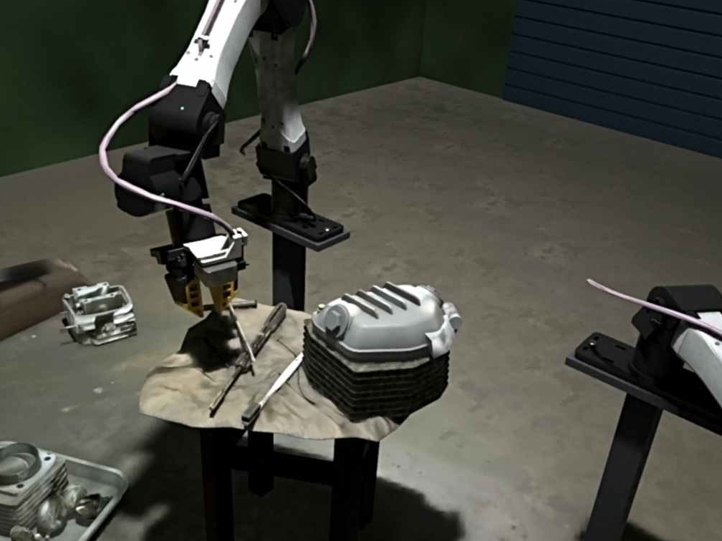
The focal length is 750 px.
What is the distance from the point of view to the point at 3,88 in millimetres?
2253

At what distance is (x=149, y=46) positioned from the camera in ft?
8.452

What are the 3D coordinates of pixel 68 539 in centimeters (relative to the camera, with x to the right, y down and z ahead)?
(-43.9, 40.4, 113.2)

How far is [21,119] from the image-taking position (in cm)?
232.6

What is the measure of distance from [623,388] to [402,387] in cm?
28.9

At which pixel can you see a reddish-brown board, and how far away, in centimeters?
(12, 288), 167.9 centimeters

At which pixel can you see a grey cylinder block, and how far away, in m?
(1,469), 1.146 m

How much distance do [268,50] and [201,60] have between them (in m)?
0.175

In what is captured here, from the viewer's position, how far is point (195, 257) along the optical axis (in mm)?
908

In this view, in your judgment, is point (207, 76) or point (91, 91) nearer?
point (207, 76)

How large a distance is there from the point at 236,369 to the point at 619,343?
51.2 cm

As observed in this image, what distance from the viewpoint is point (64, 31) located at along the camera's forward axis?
2334mm

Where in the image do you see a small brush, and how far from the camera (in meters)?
[251,410], 0.889 meters

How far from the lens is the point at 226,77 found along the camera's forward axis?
966 mm

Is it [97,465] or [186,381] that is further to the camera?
[97,465]

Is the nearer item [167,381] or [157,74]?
[167,381]

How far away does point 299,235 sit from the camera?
4.126 feet

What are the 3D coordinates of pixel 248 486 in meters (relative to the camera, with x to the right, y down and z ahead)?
(-0.185, 0.359, 1.239)

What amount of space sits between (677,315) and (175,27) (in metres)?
2.239

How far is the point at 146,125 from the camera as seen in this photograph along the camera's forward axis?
8.776ft
